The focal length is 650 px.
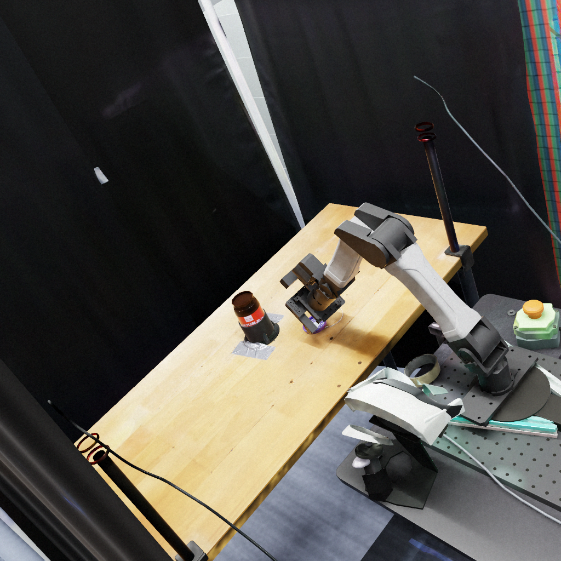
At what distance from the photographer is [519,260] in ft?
6.623

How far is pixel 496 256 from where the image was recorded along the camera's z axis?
2.041m

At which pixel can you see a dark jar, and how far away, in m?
(251,313), 1.699 m

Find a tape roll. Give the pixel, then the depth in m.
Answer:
(429, 358), 1.476 m

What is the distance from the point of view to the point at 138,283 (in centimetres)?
202.8

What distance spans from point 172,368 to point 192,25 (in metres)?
1.031

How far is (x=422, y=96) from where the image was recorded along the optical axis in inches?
70.47

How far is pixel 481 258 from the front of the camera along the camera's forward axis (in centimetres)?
207.8

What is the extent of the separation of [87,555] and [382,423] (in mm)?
1003

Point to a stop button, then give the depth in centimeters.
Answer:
(545, 334), 137.0 centimeters

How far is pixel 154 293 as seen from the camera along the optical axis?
2.073 meters

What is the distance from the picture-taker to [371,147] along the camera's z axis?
200.3 centimetres

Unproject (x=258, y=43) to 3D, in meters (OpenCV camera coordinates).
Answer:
(-0.072, -0.769, 2.119)

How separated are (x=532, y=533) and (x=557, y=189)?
1.096 m

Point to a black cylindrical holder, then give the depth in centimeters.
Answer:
[261, 332], 173.2 centimeters

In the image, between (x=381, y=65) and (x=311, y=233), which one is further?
(x=311, y=233)

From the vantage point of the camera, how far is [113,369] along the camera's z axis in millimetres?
2067

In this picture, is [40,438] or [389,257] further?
[389,257]

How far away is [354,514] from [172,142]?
138.9cm

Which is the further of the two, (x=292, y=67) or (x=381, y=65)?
(x=292, y=67)

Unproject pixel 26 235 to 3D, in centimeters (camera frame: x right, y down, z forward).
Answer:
(-69.1, -12.1, 177.3)

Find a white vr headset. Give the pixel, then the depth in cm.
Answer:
[408,414], 111.6 cm
